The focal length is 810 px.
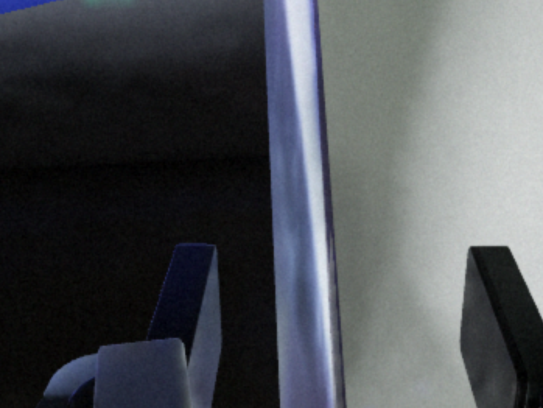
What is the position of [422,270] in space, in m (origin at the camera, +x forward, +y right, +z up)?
(0.370, 0.069, -0.030)

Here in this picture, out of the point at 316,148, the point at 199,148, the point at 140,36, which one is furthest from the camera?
the point at 199,148

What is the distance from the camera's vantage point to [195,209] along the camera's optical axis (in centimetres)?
38.2

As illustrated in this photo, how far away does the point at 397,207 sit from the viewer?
0.38 metres

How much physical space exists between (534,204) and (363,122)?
0.291 ft

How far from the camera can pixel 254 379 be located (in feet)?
1.19

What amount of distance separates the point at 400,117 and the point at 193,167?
3.98 inches

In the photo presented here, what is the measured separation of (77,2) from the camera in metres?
0.24

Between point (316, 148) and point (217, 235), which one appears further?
point (217, 235)

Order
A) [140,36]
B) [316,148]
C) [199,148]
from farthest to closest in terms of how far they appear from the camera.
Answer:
[199,148] → [140,36] → [316,148]

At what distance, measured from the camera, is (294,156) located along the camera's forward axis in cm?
17.6

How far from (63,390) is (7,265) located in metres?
0.29

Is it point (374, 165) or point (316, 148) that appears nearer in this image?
point (316, 148)

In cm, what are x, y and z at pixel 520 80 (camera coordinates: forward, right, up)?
(38.4, 11.9, 5.9)

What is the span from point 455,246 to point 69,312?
0.18m

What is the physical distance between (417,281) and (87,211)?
0.16 m

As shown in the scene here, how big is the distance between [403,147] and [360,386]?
0.370 feet

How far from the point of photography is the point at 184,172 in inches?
15.20

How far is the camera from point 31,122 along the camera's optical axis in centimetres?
33.4

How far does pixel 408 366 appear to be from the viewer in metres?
0.36

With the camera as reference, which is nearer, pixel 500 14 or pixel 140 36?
pixel 140 36

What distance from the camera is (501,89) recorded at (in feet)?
1.26

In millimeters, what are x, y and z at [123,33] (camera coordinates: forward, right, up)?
(263, -47, 55)
